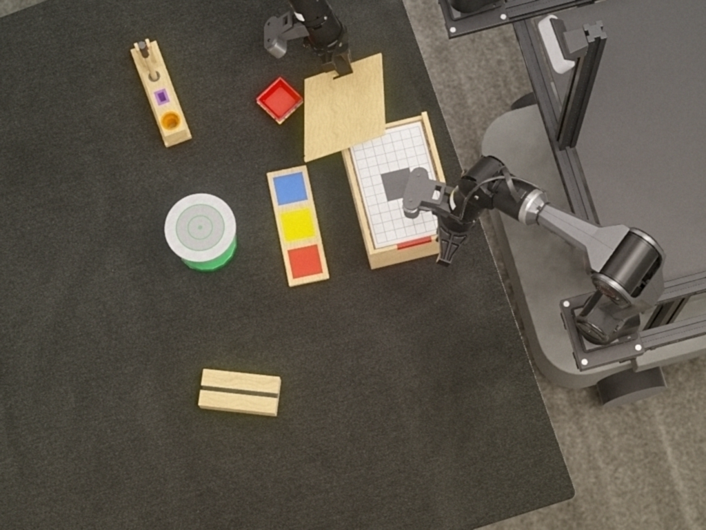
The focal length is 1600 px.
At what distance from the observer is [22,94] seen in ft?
9.494

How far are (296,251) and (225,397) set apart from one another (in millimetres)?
287

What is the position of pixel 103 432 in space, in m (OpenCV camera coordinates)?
(-0.423, 0.284, 2.723)

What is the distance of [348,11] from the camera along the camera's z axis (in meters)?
2.915

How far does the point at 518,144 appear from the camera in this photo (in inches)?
134.70

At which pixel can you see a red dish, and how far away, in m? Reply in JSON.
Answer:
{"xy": [272, 98], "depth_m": 2.855}

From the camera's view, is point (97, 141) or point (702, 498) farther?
point (702, 498)

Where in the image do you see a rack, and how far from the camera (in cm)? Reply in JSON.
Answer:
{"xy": [169, 108], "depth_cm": 282.1}

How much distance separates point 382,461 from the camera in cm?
269.3

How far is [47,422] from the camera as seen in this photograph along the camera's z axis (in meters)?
2.731

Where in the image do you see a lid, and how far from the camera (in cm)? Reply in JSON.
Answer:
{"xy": [330, 114], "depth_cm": 272.3}

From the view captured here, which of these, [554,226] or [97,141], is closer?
[554,226]

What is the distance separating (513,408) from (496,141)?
87.9cm

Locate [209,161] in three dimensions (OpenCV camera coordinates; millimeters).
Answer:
(-255, -184, 2847)

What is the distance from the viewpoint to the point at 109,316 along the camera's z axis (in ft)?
9.111

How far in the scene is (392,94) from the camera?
2.869 m

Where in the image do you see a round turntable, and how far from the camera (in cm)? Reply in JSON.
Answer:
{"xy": [210, 242], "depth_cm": 270.8}

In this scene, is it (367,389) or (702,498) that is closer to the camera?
(367,389)

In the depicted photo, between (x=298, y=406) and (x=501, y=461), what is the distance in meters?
0.354

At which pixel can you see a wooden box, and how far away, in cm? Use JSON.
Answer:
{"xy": [422, 243], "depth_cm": 270.7}

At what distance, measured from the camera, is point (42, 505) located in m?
2.693

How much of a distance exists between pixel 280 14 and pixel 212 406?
0.734 m
